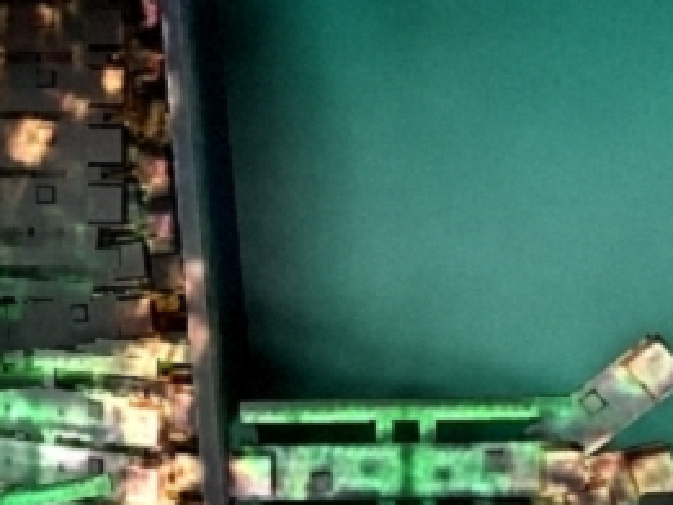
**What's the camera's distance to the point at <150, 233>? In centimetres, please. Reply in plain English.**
The point at <150, 233> sits 15.0 cm from the camera.

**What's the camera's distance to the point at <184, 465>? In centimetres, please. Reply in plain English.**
The point at <184, 465> sits 14.1 cm from the camera.

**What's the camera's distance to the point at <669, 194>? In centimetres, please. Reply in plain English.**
The point at <669, 194> sits 12.7 cm from the camera.

